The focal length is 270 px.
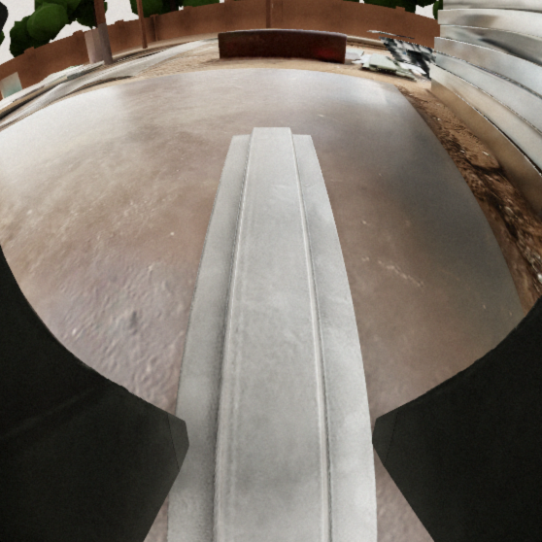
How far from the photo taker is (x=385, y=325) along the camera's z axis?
128mm

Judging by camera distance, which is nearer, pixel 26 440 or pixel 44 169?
pixel 26 440

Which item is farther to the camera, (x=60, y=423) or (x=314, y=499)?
(x=314, y=499)

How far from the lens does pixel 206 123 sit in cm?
29.1

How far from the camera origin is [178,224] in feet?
0.572

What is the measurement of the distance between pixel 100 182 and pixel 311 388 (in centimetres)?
25.3

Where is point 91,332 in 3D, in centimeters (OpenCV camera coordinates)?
(-9.8, 3.5, 12.3)

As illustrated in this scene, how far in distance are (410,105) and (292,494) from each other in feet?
1.848

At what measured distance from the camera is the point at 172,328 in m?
0.127

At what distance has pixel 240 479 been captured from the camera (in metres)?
0.078

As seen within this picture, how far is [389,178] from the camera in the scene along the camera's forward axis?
214mm

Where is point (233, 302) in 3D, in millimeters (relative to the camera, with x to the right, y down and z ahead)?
(-18, 15, 127)

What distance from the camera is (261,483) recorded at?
0.078 meters

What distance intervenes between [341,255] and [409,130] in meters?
0.273

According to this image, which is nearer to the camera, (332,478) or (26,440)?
(26,440)

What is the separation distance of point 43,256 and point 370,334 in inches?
9.12

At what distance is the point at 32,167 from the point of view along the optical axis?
0.263m

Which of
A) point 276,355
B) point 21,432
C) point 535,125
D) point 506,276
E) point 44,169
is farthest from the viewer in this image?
point 44,169

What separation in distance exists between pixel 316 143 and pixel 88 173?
0.245 m

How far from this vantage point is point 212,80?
1.543ft

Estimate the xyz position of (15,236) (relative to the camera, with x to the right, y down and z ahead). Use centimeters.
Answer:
(-24.3, -2.9, 17.2)

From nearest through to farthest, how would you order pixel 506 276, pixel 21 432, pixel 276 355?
pixel 21 432 → pixel 276 355 → pixel 506 276

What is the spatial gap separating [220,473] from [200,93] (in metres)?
0.510
